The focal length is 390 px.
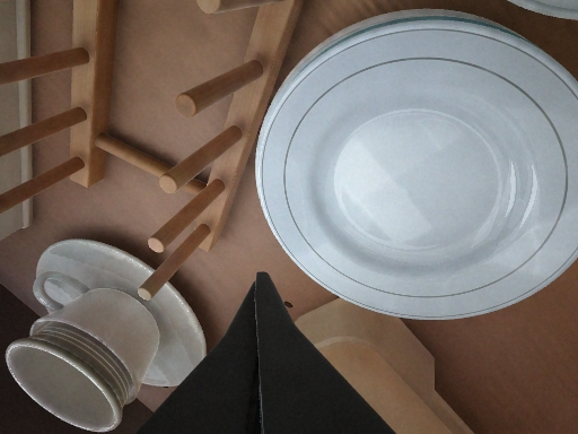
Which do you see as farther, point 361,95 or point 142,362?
point 142,362

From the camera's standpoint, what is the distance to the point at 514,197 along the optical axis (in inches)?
6.50

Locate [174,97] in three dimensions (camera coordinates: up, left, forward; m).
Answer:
(0.076, 0.073, 0.245)

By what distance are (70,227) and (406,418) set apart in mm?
308

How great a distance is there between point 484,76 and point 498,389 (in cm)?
24.6

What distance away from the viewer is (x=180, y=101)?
0.486ft

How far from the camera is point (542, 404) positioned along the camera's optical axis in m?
0.279

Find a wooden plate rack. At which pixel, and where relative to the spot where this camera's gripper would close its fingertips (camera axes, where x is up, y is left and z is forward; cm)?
(285,14), offset (11.9, -0.6, 6.9)

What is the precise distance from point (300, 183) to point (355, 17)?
0.286 feet

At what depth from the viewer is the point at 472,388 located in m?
0.292

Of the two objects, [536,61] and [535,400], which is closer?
[536,61]

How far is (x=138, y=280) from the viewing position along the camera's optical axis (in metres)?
0.335

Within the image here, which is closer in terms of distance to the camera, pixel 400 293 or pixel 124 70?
pixel 400 293

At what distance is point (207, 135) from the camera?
0.826 feet

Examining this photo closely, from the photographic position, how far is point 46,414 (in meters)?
0.400

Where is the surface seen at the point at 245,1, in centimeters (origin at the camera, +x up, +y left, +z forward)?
(7.9, 1.6, 14.1)

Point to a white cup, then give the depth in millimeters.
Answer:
[73,370], 351 millimeters

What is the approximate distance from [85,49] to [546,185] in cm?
24.9

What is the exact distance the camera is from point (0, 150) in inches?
7.93
